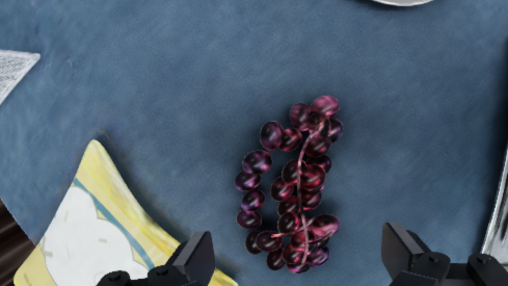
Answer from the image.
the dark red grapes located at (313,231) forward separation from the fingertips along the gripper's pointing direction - 66 millimetres
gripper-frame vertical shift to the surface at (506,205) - 16 millimetres down
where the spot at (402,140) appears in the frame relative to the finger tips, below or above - above
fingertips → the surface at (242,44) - 150 millimetres
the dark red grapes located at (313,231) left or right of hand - right
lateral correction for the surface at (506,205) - 203 millimetres right
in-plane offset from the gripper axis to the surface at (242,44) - 40 millimetres left and 114 millimetres up
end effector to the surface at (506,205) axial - 87 millimetres
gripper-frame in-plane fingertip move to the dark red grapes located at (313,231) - 13 millimetres right and 24 millimetres down
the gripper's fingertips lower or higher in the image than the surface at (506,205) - lower
